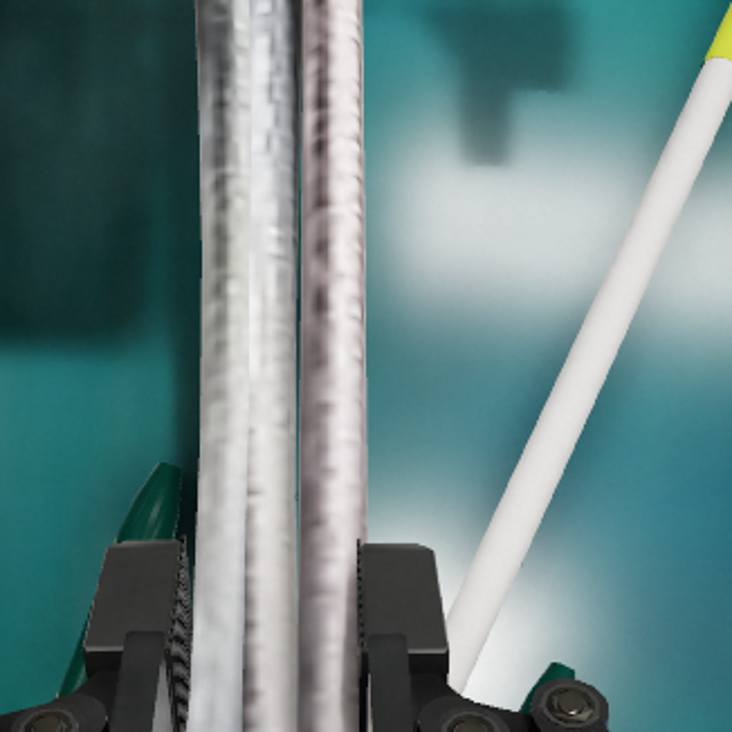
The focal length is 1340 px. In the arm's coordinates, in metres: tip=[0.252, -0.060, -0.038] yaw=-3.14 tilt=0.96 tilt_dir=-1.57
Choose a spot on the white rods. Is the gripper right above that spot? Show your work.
White rods: at (218, 165)
Spot straight below the gripper: (275, 585)
Error right in the picture ≈ -0.008 m
Error up in the picture ≈ 0.053 m
Picture right, in the arm's axes = (cos(yaw), sin(yaw)) = (cos(-3.14), sin(-3.14)) = (-1.000, -0.002)
Picture up, in the arm's axes = (-sin(yaw), cos(yaw)) = (0.002, -1.000)
Move = error right · picture right + error up · picture up = -0.008 · (-1.000, -0.002) + 0.053 · (0.002, -1.000) = (0.008, -0.053) m
New position = tip + move = (0.252, -0.060) + (0.008, -0.053) = (0.260, -0.113) m
Length of the move = √(0.008² + (-0.053)²) = 0.054 m
Lined up (within 0.02 m)? 0.054 ≥ 0.02, so no
